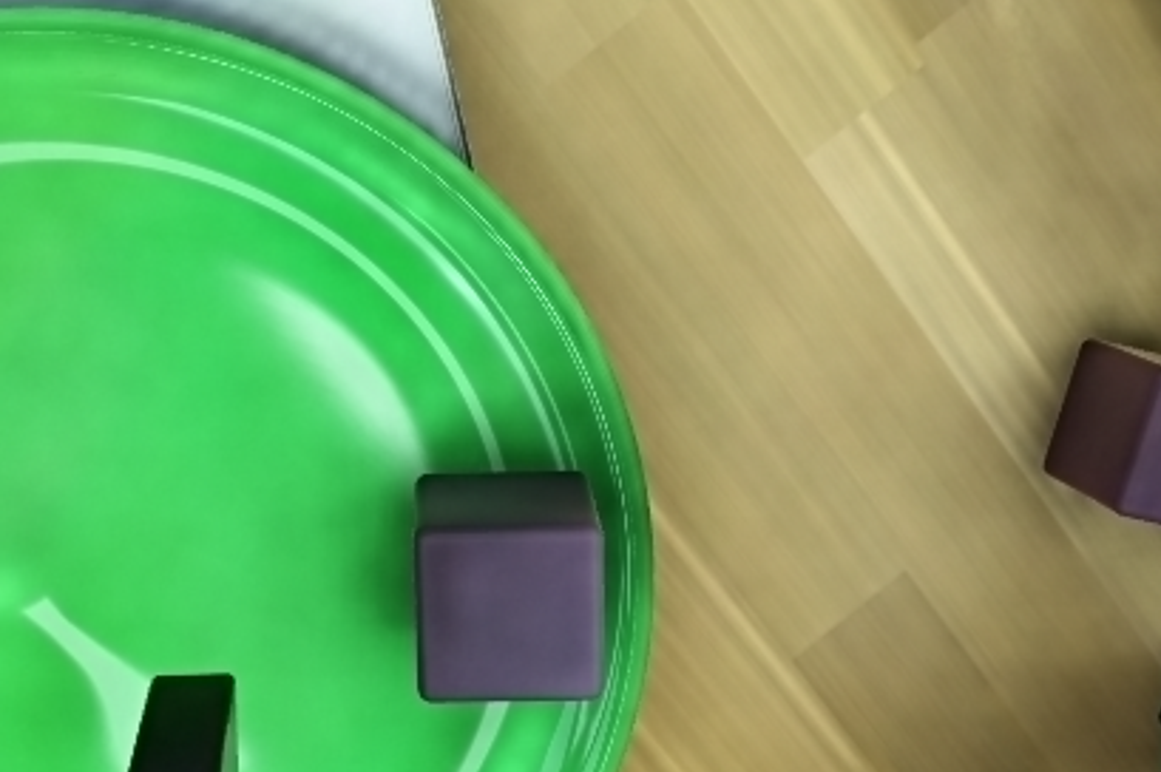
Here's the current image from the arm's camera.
Prompt: I need the width of the purple cube at 546,614. (in cm)
Response: 2.6 cm.

Prompt: What's the depth to the purple cube at 546,614? (in cm)
Response: 22.4 cm.

